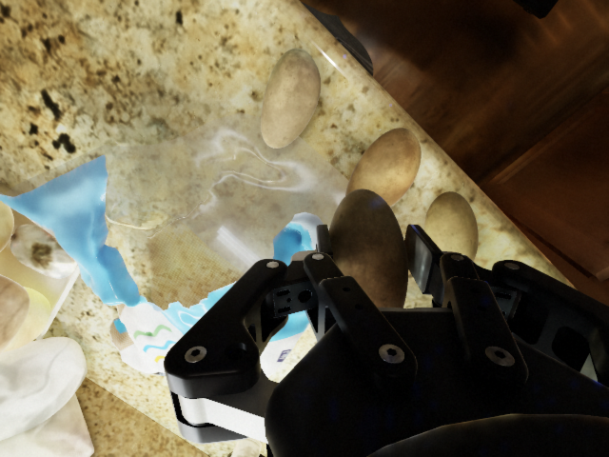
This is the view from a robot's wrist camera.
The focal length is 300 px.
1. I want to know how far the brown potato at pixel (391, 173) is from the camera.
about 252mm
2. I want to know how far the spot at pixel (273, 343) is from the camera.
about 297mm
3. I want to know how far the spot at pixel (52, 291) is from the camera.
about 433mm
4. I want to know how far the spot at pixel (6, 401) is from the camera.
about 385mm
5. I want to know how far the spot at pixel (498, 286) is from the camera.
about 114mm
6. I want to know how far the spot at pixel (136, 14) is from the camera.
about 276mm
